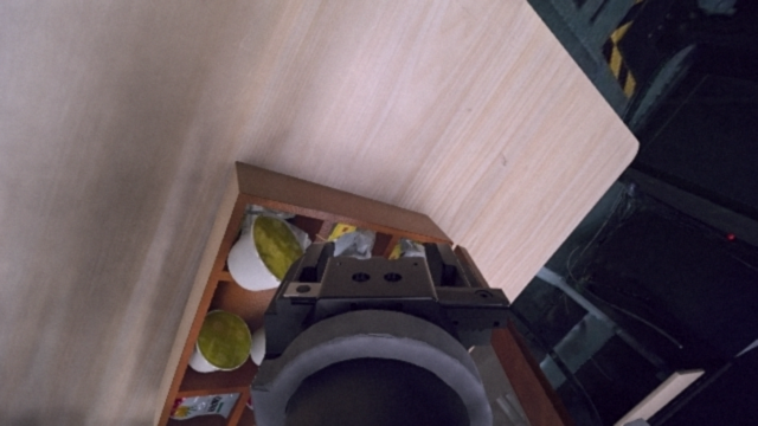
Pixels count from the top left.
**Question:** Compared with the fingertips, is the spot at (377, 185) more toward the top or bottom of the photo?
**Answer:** top

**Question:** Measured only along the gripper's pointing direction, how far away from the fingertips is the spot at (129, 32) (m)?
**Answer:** approx. 0.02 metres

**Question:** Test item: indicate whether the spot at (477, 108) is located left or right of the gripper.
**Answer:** right

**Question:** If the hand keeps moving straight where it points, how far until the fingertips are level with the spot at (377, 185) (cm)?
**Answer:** approx. 11 centimetres

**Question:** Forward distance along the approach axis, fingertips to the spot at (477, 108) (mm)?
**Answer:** approx. 128 millimetres

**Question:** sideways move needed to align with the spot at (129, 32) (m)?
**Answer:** left: 0.14 metres

